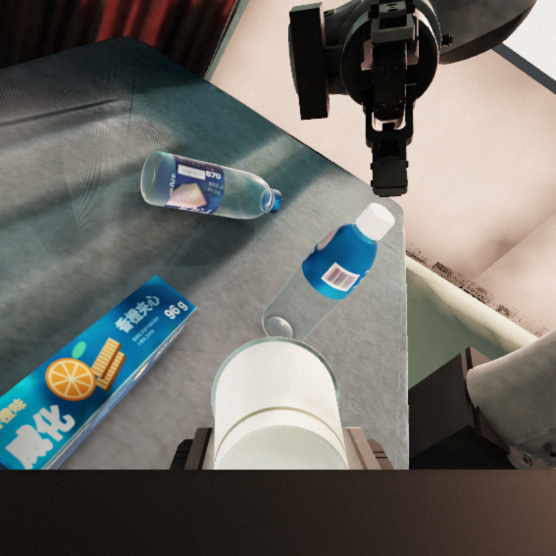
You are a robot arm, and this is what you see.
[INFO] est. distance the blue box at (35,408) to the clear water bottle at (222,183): 356 mm
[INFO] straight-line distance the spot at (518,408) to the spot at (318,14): 534 mm
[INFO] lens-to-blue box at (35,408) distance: 296 mm
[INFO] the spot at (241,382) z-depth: 208 mm
